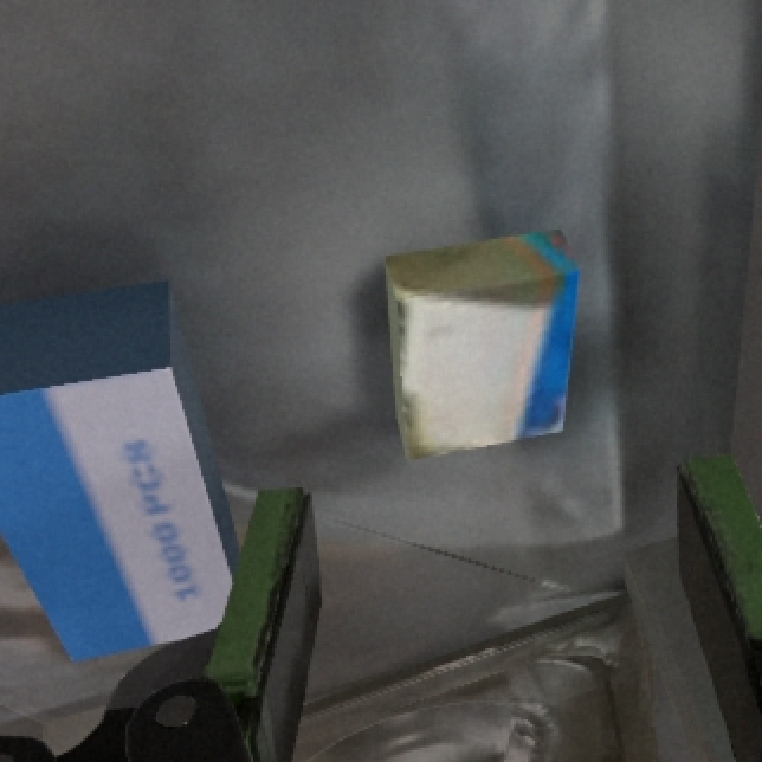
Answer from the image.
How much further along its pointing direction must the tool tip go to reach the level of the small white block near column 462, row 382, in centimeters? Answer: Approximately 4.2 cm
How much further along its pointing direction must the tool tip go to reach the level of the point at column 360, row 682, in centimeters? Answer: Approximately 9.7 cm
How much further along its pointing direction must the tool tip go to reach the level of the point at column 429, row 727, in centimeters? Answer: Approximately 11.3 cm
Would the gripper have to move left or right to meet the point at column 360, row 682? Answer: Left
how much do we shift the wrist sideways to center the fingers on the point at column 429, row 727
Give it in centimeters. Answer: 1.6 cm left
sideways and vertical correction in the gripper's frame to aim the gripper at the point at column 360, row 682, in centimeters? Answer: 3.6 cm left, 13.5 cm down
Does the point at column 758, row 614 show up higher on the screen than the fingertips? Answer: No
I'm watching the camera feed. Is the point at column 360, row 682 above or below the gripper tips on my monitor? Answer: Below
